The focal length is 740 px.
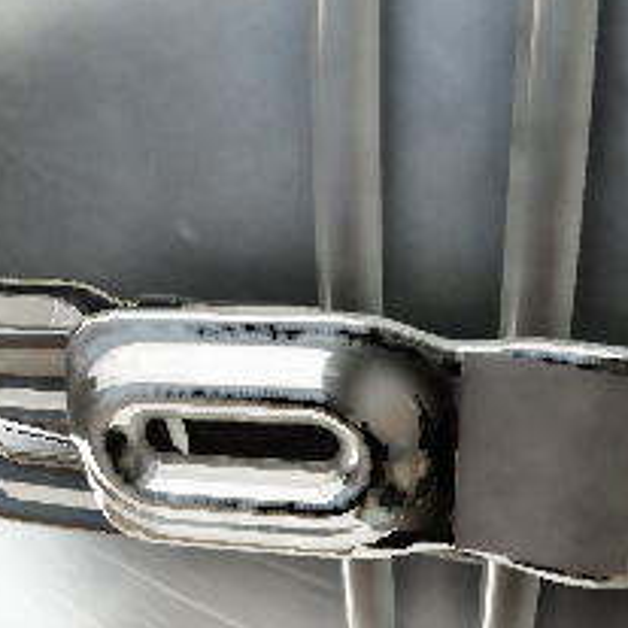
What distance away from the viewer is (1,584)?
0.521 ft

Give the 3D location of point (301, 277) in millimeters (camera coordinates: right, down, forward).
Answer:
(-2, -4, 92)

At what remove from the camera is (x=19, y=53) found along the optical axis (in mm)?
103

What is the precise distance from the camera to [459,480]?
76 mm

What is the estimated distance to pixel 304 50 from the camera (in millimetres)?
82

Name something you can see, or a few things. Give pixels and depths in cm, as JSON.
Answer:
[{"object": "metal latch", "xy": [553, 429], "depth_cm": 6.9}, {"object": "metal rod", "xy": [550, 71], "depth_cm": 6.3}]

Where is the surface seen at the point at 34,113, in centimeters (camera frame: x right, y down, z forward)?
(-4.3, -3.1, 10.5)

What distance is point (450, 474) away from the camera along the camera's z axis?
0.076 meters

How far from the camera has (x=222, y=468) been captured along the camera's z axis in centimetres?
8.1

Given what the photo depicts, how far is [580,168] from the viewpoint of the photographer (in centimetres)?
6.6

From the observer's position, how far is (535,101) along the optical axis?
64mm
